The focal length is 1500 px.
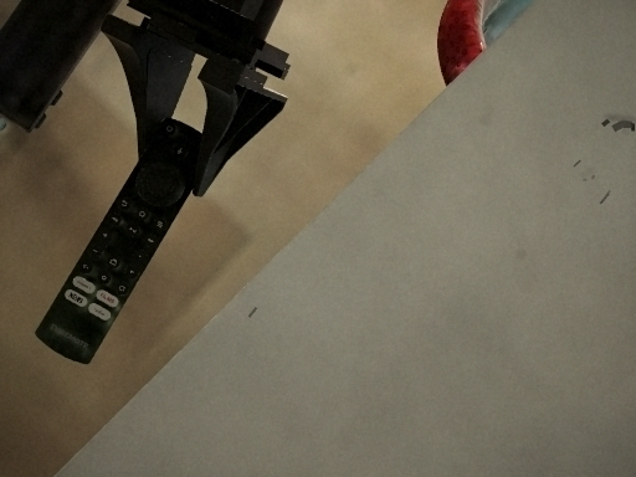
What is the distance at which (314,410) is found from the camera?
800 mm

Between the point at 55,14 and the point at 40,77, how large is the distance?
2.41 inches

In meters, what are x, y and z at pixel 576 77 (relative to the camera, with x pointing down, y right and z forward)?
(-0.091, 0.146, 0.848)

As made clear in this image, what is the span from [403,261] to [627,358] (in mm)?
133

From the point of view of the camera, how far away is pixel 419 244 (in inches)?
32.37

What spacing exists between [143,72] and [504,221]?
0.22 meters

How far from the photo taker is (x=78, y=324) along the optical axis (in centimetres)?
88.3

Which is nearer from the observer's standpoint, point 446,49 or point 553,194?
point 553,194

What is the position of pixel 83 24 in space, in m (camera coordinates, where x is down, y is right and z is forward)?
(-0.195, -0.213, 1.369)

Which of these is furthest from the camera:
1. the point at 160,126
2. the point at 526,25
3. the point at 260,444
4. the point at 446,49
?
the point at 446,49

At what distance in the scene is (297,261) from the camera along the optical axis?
2.676 ft

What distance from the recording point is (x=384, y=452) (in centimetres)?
79.8

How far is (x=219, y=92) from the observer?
0.83 meters

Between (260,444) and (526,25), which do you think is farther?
(526,25)

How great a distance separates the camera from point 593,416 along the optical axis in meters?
0.81

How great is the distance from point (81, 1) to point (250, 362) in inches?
26.02

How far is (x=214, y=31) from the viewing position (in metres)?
0.82

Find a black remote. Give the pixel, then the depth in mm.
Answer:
(147,189), 901 mm
